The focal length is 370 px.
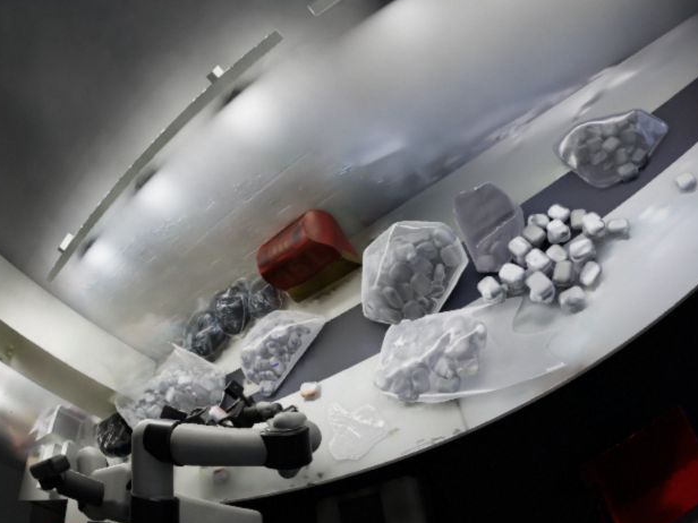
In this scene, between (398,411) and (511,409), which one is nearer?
(511,409)

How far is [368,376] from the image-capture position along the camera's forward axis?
94.8 centimetres

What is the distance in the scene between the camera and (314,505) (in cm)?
153.5

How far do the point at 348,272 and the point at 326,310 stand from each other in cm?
15.0

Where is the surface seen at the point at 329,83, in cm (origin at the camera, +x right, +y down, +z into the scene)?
(-5.4, -51.7, 97.1)

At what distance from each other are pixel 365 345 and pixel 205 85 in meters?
0.88

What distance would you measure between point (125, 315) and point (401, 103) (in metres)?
1.47

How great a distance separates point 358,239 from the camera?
1.33 m

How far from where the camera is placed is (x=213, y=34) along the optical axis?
816 mm

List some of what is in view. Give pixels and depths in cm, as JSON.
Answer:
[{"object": "translucent bag", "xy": [431, 371], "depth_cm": 77.5}, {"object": "flat clear bag", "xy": [350, 444], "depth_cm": 84.2}]

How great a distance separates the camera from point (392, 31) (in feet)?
2.92

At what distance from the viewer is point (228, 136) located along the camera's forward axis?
1028mm

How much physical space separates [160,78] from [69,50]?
0.33 metres

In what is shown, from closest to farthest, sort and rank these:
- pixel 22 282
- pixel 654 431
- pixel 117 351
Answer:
1. pixel 654 431
2. pixel 22 282
3. pixel 117 351

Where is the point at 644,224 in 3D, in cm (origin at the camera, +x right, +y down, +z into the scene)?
(72.6, -8.0, 69.0)

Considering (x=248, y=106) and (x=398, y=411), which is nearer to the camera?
(x=398, y=411)

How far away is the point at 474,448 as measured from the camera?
1318 mm

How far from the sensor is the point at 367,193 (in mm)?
1243
